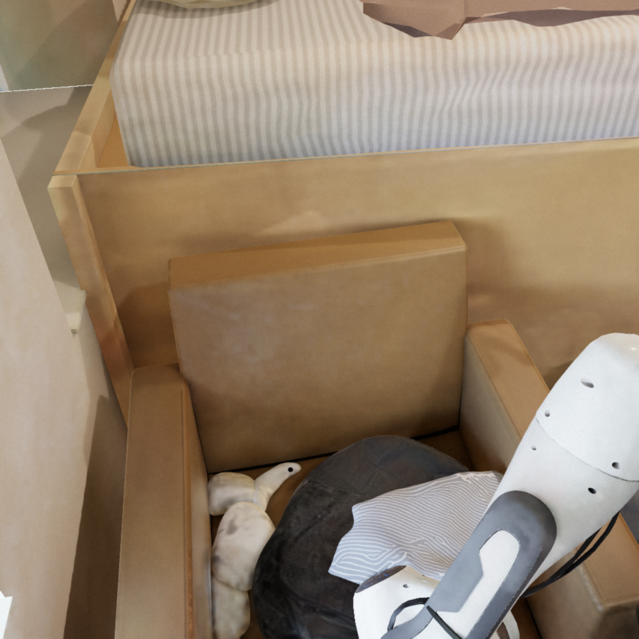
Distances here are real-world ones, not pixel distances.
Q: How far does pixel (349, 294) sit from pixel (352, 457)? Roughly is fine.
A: approximately 31cm
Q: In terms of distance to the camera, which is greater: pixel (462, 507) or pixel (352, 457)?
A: pixel (352, 457)
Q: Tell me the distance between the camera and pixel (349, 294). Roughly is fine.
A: approximately 128cm
